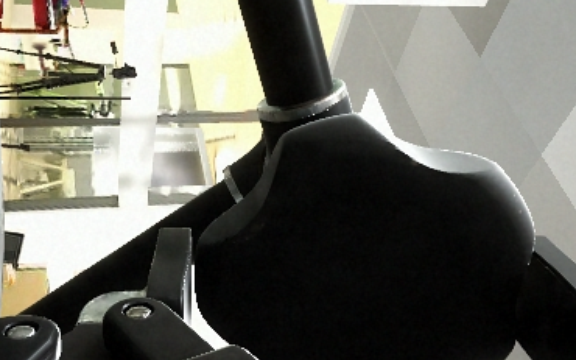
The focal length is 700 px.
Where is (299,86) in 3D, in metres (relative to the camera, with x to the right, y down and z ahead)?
(0.003, -0.025, 0.191)

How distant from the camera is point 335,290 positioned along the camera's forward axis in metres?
0.146

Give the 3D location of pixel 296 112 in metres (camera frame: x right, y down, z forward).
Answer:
(0.002, -0.018, 0.190)

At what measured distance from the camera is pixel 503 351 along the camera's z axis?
156 millimetres

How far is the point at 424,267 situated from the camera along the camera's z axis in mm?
146

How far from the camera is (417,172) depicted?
0.140 meters

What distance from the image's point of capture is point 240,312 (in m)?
0.148

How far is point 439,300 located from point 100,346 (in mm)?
72

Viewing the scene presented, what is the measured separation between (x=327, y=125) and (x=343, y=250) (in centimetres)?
2.5

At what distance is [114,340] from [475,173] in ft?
0.254

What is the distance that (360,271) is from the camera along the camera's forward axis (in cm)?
14.5

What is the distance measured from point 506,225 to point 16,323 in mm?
96

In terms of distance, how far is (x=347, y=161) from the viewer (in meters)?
0.138

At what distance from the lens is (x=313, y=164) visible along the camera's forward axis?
5.44 inches

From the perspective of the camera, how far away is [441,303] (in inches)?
5.88

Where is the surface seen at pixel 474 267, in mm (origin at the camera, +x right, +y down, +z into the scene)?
(38, 18, 147)

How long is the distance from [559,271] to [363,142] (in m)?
0.047

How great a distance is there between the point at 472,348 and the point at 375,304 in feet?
0.079
